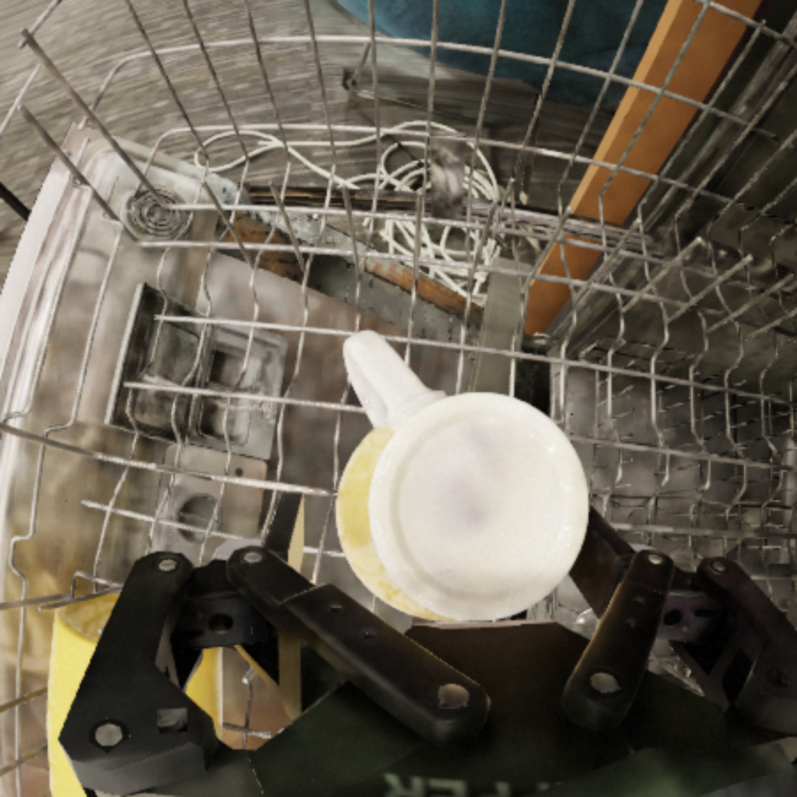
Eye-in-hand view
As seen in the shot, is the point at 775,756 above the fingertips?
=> Nope.
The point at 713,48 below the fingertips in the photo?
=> Nope.
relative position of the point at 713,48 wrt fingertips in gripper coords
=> 8.9 inches to the right, 10.5 inches up and 5.2 inches forward in the hand's frame.
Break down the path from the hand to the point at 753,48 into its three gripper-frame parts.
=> Roughly 8.6 inches to the right, 9.7 inches up and 3.2 inches forward.
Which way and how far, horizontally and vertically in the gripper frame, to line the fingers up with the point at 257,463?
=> In the tool frame, pointing the fingers straight at the point at 257,463 calls for a shift of 3.9 inches to the left and 2.5 inches down.
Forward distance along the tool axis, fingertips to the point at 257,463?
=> Estimated 7.8 inches.
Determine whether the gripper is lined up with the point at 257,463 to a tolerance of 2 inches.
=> Nope.
